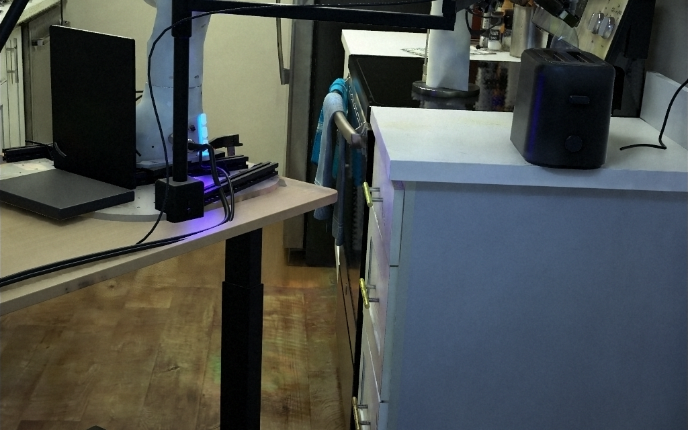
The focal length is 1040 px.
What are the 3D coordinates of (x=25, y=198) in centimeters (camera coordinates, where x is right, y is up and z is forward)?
(-54.1, 2.8, 176.2)

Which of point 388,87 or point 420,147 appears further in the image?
point 388,87

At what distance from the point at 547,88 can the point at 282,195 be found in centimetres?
53.5

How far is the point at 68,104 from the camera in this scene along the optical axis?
74.55 inches

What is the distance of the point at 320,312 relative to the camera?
353.6 cm

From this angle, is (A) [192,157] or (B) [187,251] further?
(A) [192,157]

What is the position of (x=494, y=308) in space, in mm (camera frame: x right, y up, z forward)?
(293, -182, 2024)

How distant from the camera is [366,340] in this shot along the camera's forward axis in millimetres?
2402

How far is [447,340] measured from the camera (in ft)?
6.69

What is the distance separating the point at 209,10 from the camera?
1702 mm

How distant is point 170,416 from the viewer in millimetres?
2797

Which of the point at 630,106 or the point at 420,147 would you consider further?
the point at 630,106

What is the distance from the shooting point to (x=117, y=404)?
2841 millimetres

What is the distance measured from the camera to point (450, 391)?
2.07 meters

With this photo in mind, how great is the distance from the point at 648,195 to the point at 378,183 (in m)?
0.58

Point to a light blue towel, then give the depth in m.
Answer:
(322,176), 2.776 m

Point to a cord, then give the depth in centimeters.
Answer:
(101, 257), 157.0 centimeters

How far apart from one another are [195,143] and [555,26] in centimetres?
122.8

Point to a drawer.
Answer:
(391,205)

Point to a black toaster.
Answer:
(555, 94)

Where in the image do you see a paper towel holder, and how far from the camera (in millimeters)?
(418, 88), 2544 millimeters

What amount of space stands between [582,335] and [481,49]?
146.5 centimetres

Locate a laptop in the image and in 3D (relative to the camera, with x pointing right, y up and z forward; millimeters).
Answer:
(90, 142), at (-460, 132, 1881)
